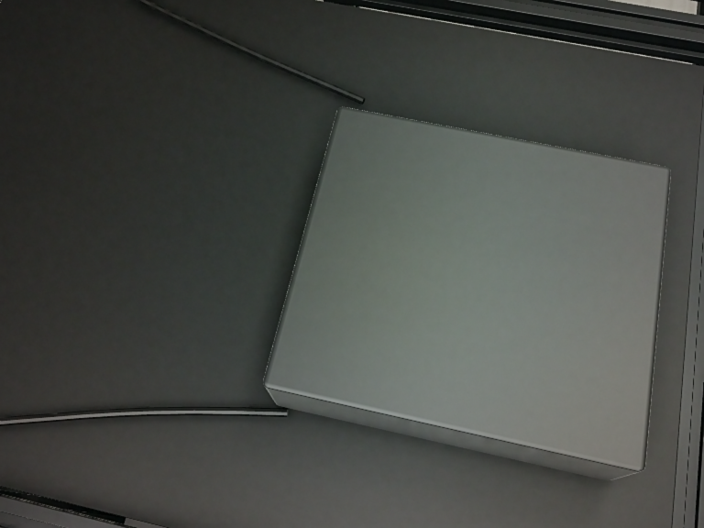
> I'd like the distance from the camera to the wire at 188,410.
Approx. 56.9cm.
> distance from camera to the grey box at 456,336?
Approx. 52.0cm.
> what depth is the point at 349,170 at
Approx. 56.9cm.
